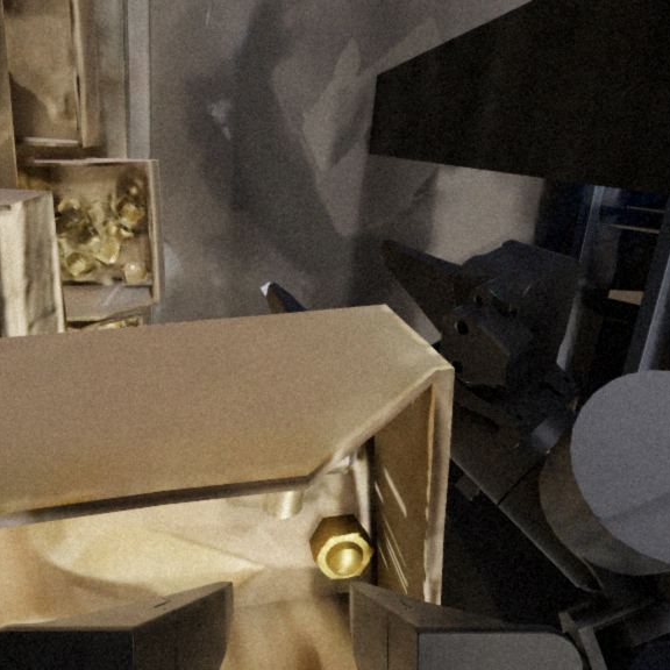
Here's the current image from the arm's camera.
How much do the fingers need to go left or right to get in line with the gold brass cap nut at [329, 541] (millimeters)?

Right: 13 millimeters

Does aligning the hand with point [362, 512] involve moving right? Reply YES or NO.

YES

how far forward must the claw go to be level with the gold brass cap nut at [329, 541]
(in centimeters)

Roughly 4.7 centimeters

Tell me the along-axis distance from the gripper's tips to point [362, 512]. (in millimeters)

Roughly 59 millimeters

